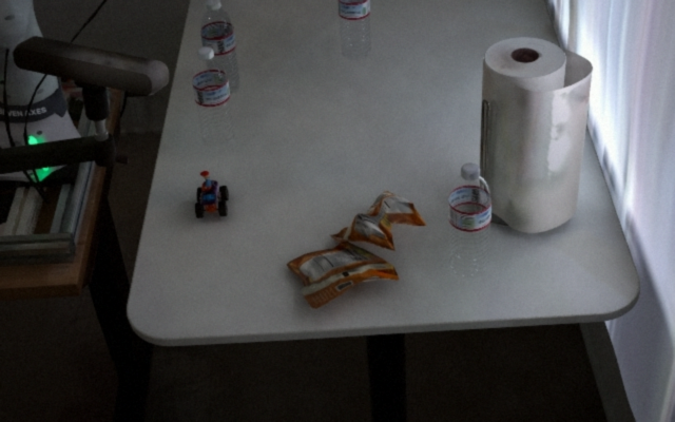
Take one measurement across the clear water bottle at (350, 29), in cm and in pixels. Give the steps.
Real size ~ 5.9 cm
Edge pixels: (340, 30), (370, 29)
Size in pixels = sqrt((370 - 340)**2 + (30 - 29)**2) = 30 px
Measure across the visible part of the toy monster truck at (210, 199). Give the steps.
Real size ~ 5.6 cm
Edge pixels: (197, 199), (228, 199)
Size in pixels = 228 - 197 = 31 px
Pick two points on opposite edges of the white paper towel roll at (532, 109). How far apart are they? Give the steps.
Real size ~ 30.5 cm
Edge pixels: (519, 230), (540, 39)
Size in pixels = sqrt((540 - 519)**2 + (230 - 39)**2) = 192 px
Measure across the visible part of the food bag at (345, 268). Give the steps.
Real size ~ 13.0 cm
Edge pixels: (303, 283), (379, 256)
Size in pixels = sqrt((379 - 303)**2 + (283 - 256)**2) = 81 px
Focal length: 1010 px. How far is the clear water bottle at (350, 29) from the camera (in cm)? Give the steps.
Distance from the camera = focal length * real size / size in pixels = 1010 * 5.9 / 30 = 198.6 cm
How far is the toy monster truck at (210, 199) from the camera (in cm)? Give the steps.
Distance from the camera = focal length * real size / size in pixels = 1010 * 5.6 / 31 = 182.5 cm
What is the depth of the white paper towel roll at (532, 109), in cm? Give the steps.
Distance from the camera = focal length * real size / size in pixels = 1010 * 30.5 / 192 = 160.4 cm
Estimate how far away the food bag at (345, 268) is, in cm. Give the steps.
Distance from the camera = focal length * real size / size in pixels = 1010 * 13.0 / 81 = 162.1 cm
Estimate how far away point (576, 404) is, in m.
2.29
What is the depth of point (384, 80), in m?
2.01
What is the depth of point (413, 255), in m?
1.62
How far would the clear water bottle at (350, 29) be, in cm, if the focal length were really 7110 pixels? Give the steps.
Distance from the camera = focal length * real size / size in pixels = 7110 * 5.9 / 30 = 1398.3 cm
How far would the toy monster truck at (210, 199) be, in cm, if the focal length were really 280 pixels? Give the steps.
Distance from the camera = focal length * real size / size in pixels = 280 * 5.6 / 31 = 50.6 cm
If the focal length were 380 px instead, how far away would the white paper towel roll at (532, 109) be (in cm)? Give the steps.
Distance from the camera = focal length * real size / size in pixels = 380 * 30.5 / 192 = 60.4 cm
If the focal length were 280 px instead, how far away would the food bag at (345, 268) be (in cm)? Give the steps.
Distance from the camera = focal length * real size / size in pixels = 280 * 13.0 / 81 = 44.9 cm
